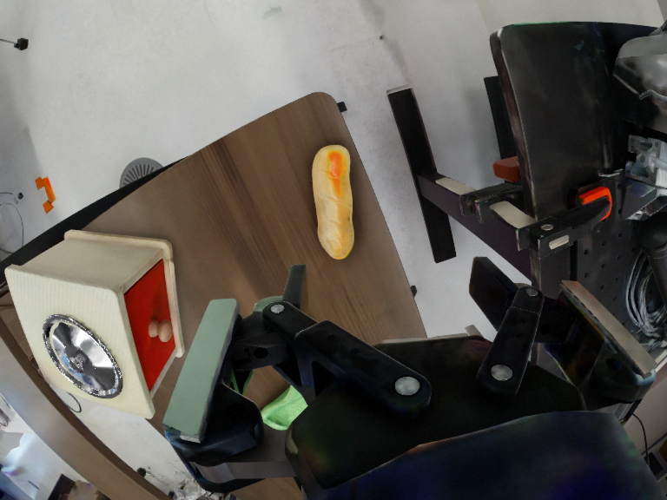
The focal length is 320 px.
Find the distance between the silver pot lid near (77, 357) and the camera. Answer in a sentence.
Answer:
The silver pot lid near (77, 357) lies at roughly 21.6 centimeters from the camera.
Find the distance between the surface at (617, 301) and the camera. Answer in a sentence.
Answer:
The surface at (617, 301) lies at roughly 25.4 centimeters from the camera.
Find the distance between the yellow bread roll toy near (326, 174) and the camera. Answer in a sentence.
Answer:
The yellow bread roll toy near (326, 174) lies at roughly 25.9 centimeters from the camera.
